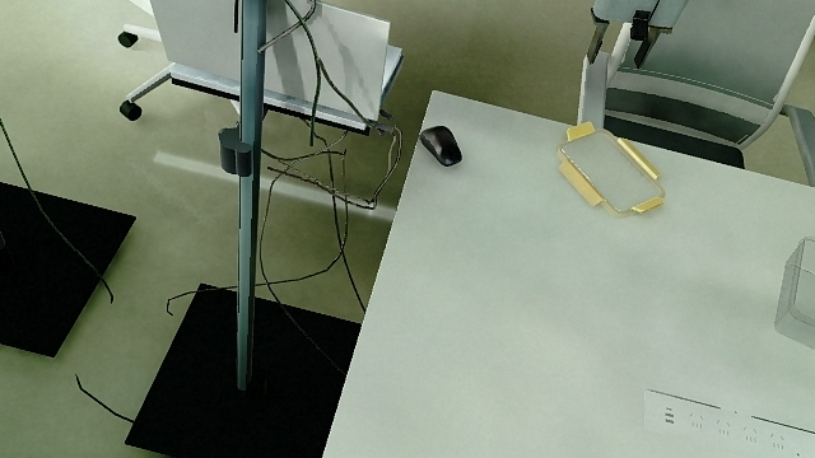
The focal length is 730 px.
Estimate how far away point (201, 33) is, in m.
1.091
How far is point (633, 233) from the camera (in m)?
1.323
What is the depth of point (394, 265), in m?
1.201
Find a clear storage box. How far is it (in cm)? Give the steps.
Position in the image: (599, 167)
Opposite edges: (567, 131), (648, 211)
Apparent size = √((648 - 567)² + (211 - 131)²) = 114 px
Real size ≈ 22.5 cm
Distance = focal length × real size / apparent size = 730 × 22.5 / 114 = 144.1 cm
